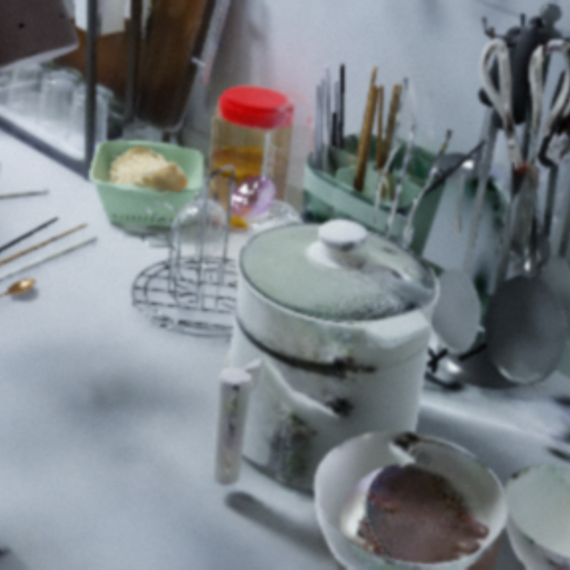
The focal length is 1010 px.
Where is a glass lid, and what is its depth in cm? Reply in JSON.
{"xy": [353, 285], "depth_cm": 78.8}
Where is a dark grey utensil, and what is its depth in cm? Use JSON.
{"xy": [531, 353], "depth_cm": 95.2}
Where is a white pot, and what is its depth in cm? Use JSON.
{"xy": [282, 329], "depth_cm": 77.5}
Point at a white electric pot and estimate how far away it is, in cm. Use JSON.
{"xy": [256, 388], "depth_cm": 81.5}
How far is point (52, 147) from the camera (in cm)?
129.2
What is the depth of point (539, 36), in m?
0.856
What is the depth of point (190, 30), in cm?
121.9
